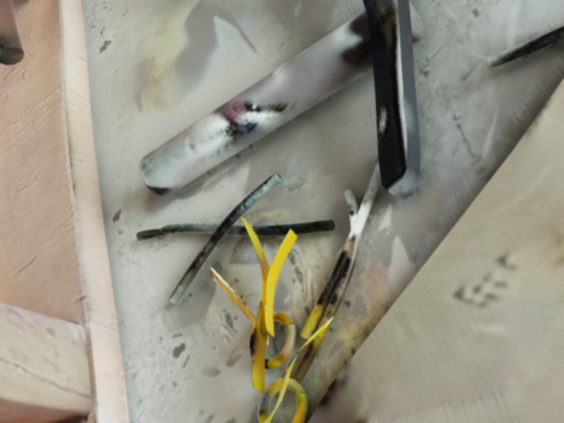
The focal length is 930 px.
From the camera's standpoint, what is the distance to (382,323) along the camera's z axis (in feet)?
1.08

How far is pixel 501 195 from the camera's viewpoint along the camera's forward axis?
315 mm

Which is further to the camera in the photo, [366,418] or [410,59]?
[410,59]

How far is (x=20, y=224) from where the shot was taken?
19.99 inches

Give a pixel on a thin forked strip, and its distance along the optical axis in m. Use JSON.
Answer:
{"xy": [352, 241], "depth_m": 0.364}

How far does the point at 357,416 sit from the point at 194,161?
0.508ft

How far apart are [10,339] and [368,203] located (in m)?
0.16

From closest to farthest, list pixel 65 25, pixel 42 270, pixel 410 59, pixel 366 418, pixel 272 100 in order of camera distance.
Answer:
pixel 366 418, pixel 410 59, pixel 272 100, pixel 42 270, pixel 65 25

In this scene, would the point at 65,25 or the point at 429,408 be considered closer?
the point at 429,408

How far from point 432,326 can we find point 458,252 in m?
0.03

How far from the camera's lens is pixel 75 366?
1.384 ft

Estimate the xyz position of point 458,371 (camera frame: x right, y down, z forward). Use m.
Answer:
(0.057, 0.052, 0.303)

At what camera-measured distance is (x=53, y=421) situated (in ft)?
1.35

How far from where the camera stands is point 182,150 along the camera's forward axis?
42.8 cm

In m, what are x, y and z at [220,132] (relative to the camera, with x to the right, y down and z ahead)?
(-0.027, -0.035, 0.416)

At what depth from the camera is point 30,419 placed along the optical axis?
1.328 feet

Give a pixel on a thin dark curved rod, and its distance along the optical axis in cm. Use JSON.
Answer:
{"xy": [192, 270], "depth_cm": 42.0}

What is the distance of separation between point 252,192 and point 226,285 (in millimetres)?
41

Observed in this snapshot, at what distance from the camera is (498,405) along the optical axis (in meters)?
0.29

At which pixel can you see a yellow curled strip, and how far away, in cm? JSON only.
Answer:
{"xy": [266, 326], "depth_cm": 36.2}
